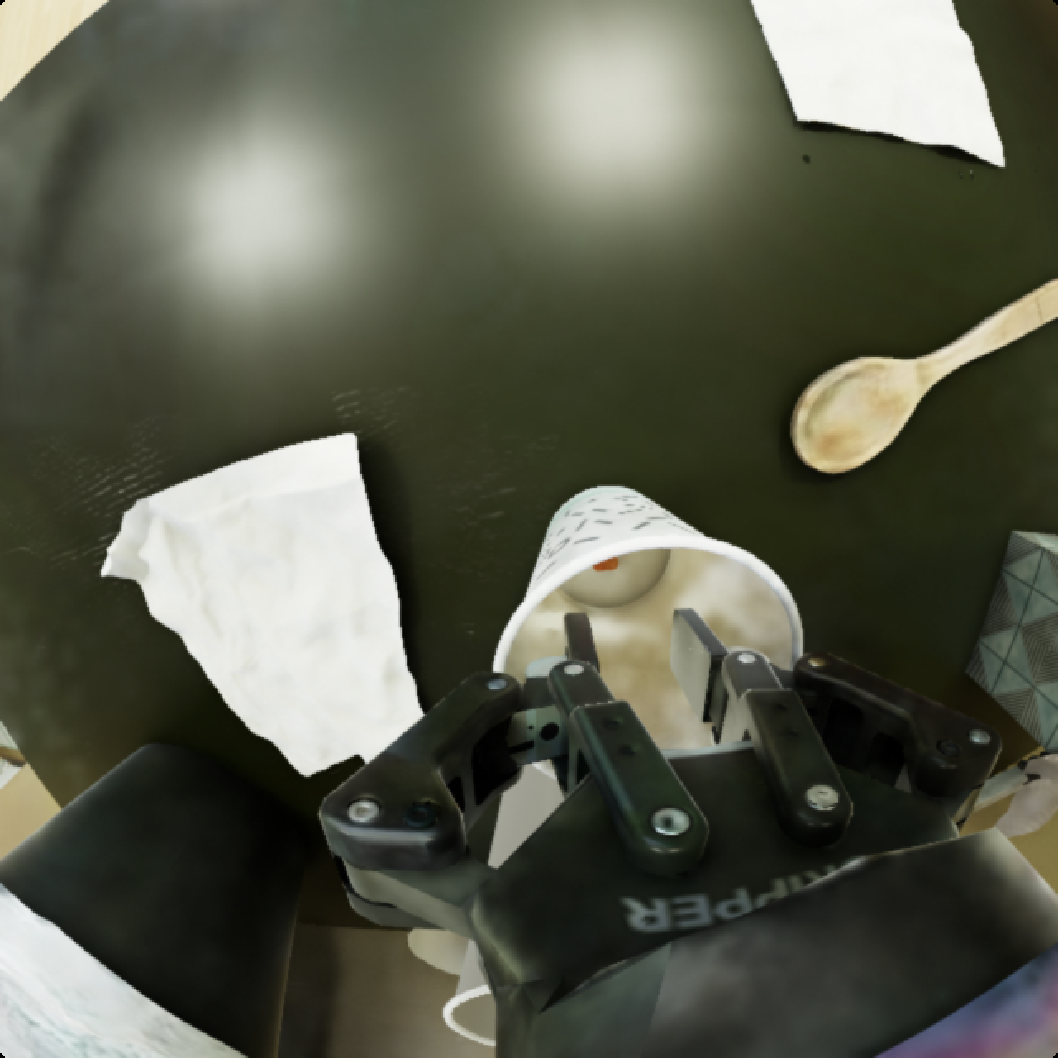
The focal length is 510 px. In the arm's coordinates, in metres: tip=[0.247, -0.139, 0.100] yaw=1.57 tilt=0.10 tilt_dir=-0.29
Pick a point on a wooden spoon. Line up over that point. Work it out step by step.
Wooden spoon: pixel (850, 400)
Where the gripper would land: (604, 562)
Gap right in the picture ≈ 0.121 m
Gap up in the picture ≈ 0.078 m
Picture right, in the arm's axes = (cos(yaw), sin(yaw)) = (cos(1.57), sin(1.57)) = (0.001, 1.000)
Picture up, in the arm's axes = (-sin(yaw), cos(yaw)) = (-1.000, 0.001)
Move = gap right × picture right + gap up × picture up = 0.121 × (0.001, 1.000) + 0.078 × (-1.000, 0.001) = (-0.078, 0.121) m
Target = tip + move = (0.247, -0.139) + (-0.078, 0.121) = (0.169, -0.018) m
Distance to move = √((-0.078)² + 0.121²) = 0.144 m
Lined up before moving (within 0.02 m)? 0.144 ≥ 0.02, so no
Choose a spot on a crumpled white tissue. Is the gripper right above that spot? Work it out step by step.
Crumpled white tissue: pixel (290, 533)
Where the gripper would land: (604, 562)
Gap right in the picture ≈ -0.153 m
Gap up in the picture ≈ 0.011 m
Picture right, in the arm's axes = (cos(yaw), sin(yaw)) = (cos(1.57), sin(1.57)) = (0.001, 1.000)
Picture up, in the arm's axes = (-sin(yaw), cos(yaw)) = (-1.000, 0.001)
Move = gap right × picture right + gap up × picture up = -0.153 × (0.001, 1.000) + 0.011 × (-1.000, 0.001) = (-0.011, -0.153) m
Target = tip + move = (0.247, -0.139) + (-0.011, -0.153) = (0.236, -0.292) m
Distance to move = √((-0.011)² + (-0.153)²) = 0.153 m
Lined up (within 0.02 m)? 0.153 ≥ 0.02, so no
